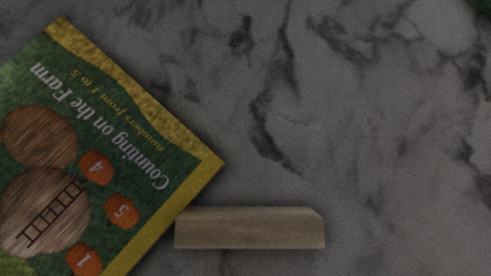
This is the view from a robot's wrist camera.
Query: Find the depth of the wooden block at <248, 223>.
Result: About 11.1 cm.
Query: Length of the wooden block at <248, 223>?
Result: About 7.4 cm.
